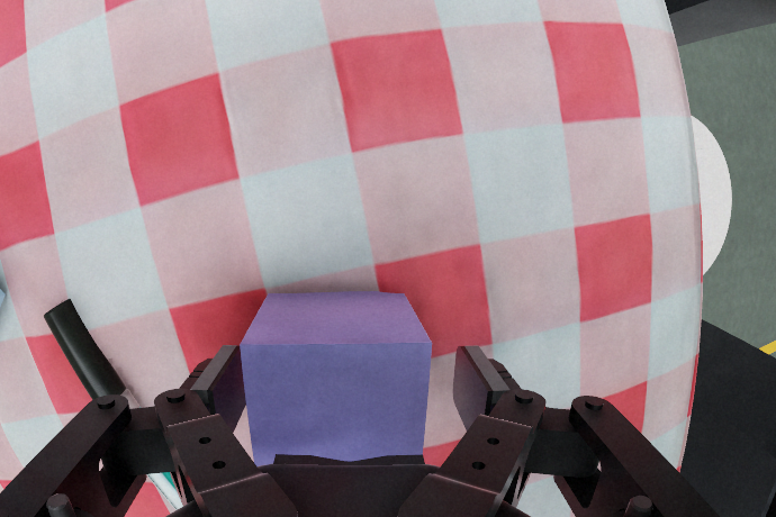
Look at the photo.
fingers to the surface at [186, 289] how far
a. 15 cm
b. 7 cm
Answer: b
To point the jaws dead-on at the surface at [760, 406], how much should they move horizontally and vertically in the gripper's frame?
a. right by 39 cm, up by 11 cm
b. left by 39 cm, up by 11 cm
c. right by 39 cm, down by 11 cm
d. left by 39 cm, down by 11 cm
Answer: c
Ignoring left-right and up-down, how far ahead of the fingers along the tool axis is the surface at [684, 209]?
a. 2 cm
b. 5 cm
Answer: a
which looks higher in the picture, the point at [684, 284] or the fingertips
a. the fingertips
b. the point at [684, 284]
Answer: b
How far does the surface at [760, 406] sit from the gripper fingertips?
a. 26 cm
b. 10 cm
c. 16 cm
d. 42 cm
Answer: d
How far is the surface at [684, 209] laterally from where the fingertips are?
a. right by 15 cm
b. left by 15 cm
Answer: a
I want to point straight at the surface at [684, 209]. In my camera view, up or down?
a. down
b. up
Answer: b
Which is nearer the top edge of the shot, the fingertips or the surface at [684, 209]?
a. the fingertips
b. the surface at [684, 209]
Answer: b
